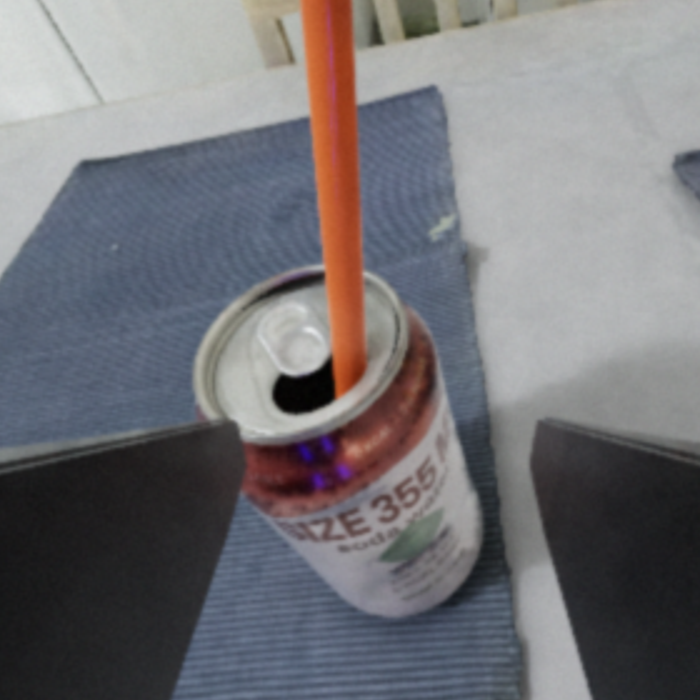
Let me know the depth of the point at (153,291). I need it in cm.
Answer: 38.5cm
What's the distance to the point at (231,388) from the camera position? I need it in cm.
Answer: 14.8cm
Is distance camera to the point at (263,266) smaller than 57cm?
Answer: yes
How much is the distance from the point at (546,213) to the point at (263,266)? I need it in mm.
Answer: 176mm
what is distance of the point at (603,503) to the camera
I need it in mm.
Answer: 67mm
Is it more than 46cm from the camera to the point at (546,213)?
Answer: no
